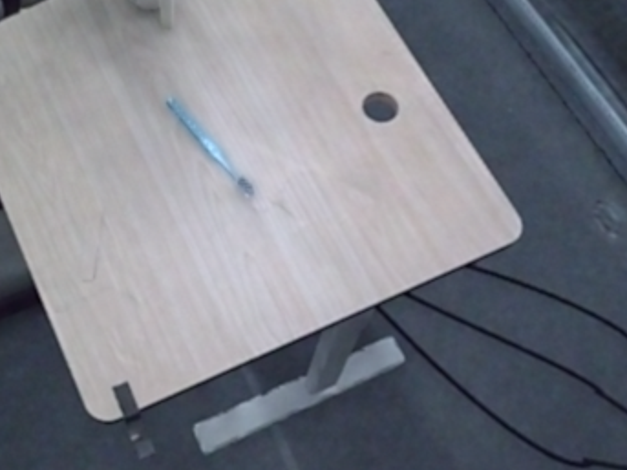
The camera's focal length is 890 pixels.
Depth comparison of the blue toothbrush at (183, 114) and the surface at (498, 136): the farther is the surface at (498, 136).
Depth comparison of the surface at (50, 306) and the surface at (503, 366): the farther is the surface at (503, 366).
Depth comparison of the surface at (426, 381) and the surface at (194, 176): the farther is the surface at (426, 381).
